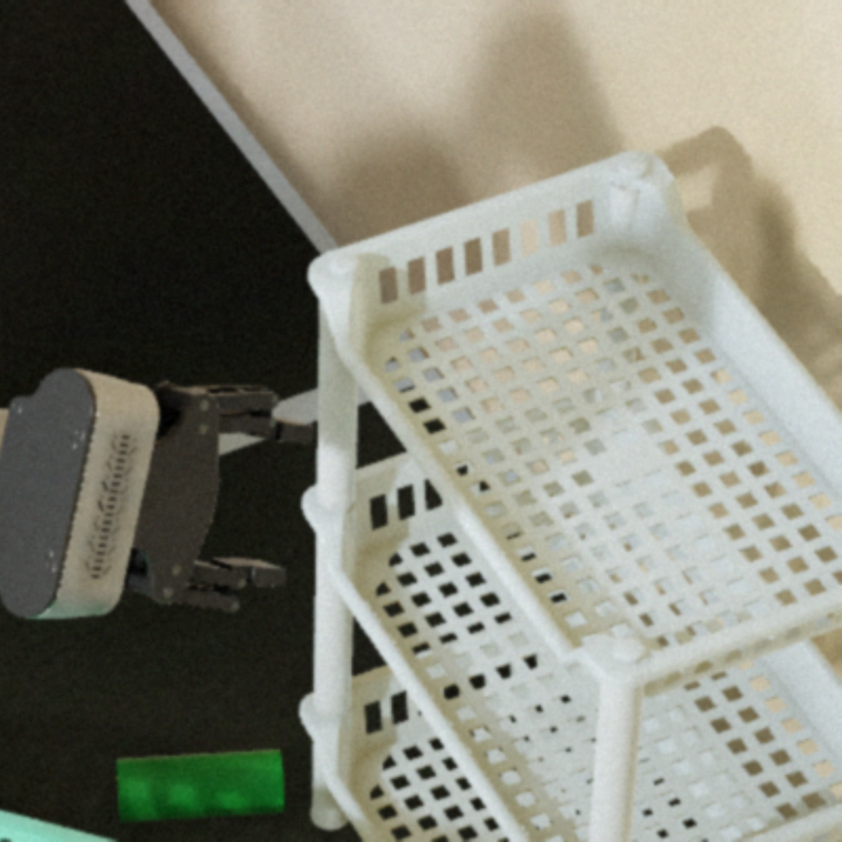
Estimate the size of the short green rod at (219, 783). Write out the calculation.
True span ≈ 8.0 cm
Edges: (117, 790), (283, 780)
Apparent span = √((283 − 117)² + (790 − 780)²) = 166 px
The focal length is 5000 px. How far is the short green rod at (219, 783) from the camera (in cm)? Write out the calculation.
Distance = focal length × true span / apparent span = 5000 × 8.0 / 166 = 241.0 cm
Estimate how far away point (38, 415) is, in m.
1.93
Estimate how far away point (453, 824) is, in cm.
235.8
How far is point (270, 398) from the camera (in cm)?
210.3
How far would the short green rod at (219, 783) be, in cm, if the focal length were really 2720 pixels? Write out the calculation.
Distance = focal length × true span / apparent span = 2720 × 8.0 / 166 = 131.1 cm
